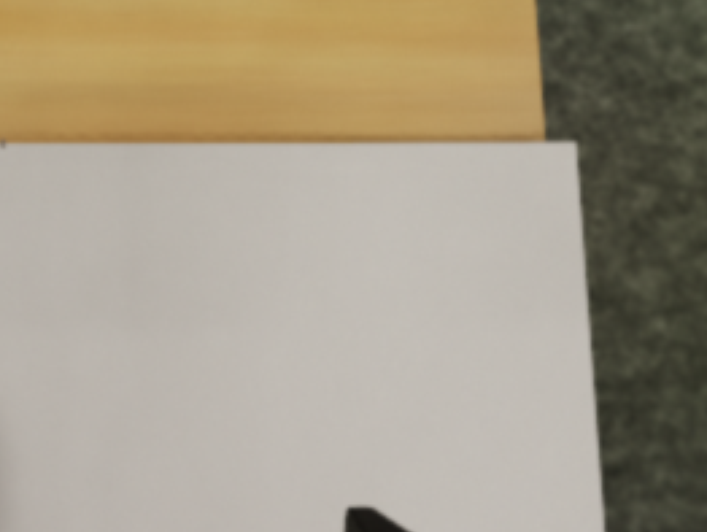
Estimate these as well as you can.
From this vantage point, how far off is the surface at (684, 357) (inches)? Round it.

39

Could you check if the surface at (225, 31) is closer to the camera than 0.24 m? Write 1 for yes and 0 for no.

0

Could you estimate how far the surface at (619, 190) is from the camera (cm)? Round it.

102

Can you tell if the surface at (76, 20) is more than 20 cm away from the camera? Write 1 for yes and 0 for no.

1

